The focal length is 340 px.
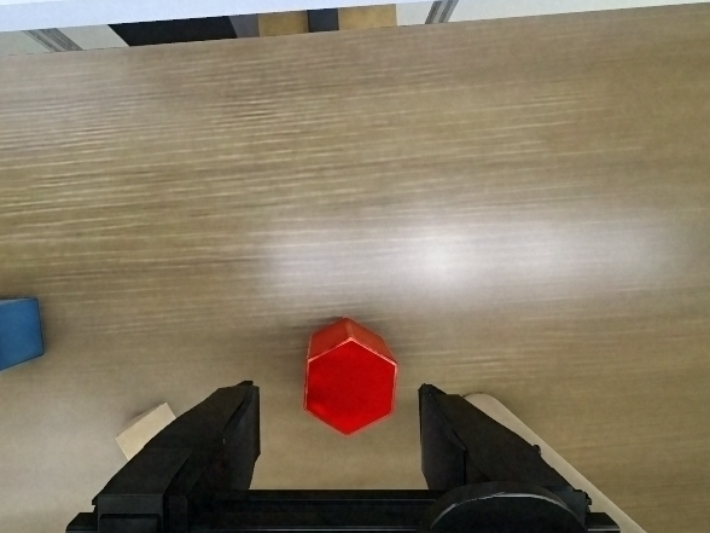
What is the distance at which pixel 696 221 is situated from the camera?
18.7cm

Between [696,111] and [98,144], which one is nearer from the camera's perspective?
[98,144]

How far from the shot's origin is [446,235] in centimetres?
17.8

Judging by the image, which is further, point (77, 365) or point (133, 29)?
point (133, 29)

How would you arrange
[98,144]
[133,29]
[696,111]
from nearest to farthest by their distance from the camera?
[98,144] < [696,111] < [133,29]

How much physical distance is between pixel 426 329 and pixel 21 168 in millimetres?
223

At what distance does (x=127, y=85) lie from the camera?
0.163 meters

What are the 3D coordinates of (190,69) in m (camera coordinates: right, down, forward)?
(-0.082, -0.098, 0.165)

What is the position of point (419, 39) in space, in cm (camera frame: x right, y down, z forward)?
(3.1, -11.2, 17.2)

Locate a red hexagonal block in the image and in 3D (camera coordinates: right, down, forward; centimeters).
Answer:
(358, 390), at (0.1, 5.1, 13.8)

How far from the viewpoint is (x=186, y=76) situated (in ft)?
0.540

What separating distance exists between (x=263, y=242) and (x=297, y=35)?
10.3cm

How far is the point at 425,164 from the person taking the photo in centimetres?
17.6

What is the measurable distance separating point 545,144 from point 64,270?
25.4cm

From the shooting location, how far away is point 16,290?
0.538 ft

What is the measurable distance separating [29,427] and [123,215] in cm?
12.5

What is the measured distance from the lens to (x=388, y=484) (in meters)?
0.184

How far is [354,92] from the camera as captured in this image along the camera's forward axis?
0.171m
